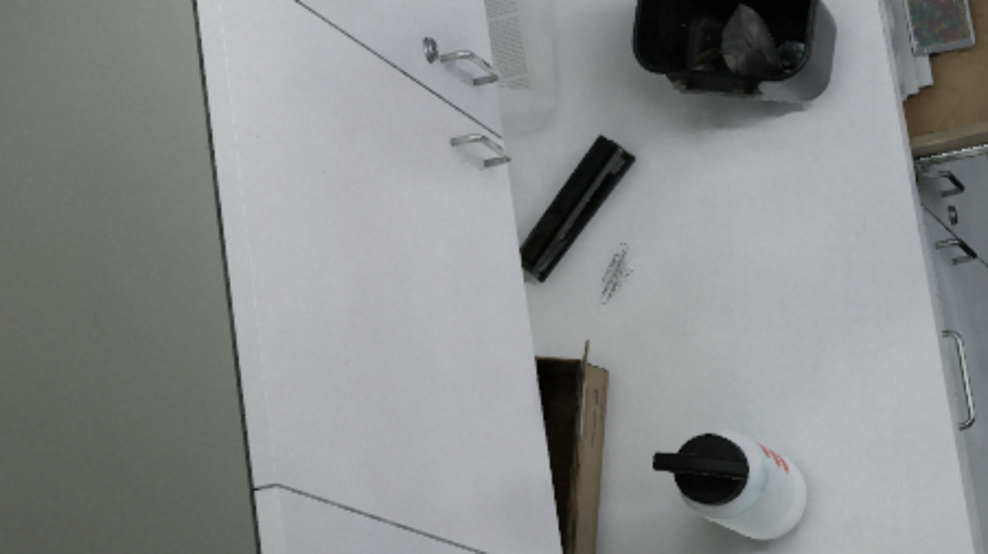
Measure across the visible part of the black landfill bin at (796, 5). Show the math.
Physical size ~ 22.3 cm
Edge pixels: (635, 19), (836, 35)
Size in the image = sqrt((836 - 635)**2 + (35 - 19)**2) = 202 px
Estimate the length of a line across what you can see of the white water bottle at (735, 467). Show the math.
Physical size ~ 9.2 cm
Edge pixels: (709, 520), (751, 438)
Size in the image = sqrt((751 - 709)**2 + (520 - 438)**2) = 92 px
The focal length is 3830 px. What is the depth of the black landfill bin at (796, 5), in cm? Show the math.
Depth = focal length * physical size / size in the image = 3830 * 22.3 / 202 = 422.8 cm
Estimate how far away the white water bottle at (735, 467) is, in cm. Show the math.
Depth = focal length * physical size / size in the image = 3830 * 9.2 / 92 = 383.0 cm
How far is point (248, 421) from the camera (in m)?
2.888
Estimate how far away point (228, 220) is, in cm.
293.6
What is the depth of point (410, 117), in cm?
342.0
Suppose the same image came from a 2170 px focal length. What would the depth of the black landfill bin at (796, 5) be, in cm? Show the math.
Depth = focal length * physical size / size in the image = 2170 * 22.3 / 202 = 239.6 cm
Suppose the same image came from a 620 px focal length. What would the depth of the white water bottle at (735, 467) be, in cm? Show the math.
Depth = focal length * physical size / size in the image = 620 * 9.2 / 92 = 62.0 cm
